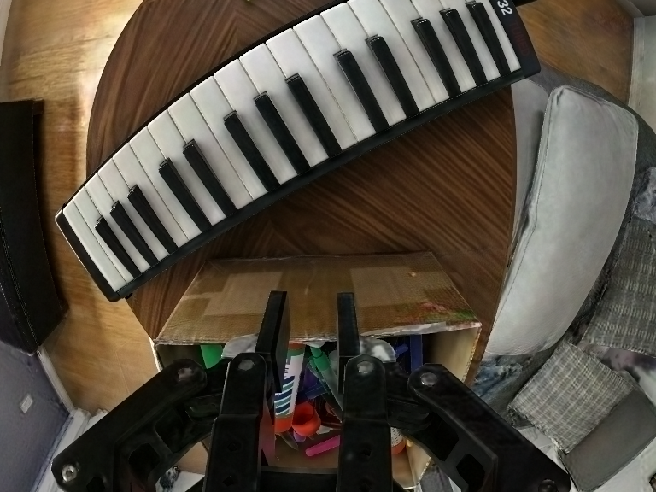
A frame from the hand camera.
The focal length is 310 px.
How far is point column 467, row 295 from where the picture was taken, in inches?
Close to 11.1 in.
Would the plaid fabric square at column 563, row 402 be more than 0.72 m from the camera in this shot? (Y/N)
Y.
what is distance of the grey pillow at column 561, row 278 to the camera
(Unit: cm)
54.8 cm from the camera.
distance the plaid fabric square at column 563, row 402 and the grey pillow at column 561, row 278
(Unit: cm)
Roughly 85.3 cm in a straight line.
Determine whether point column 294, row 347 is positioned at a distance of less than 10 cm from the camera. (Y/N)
N.
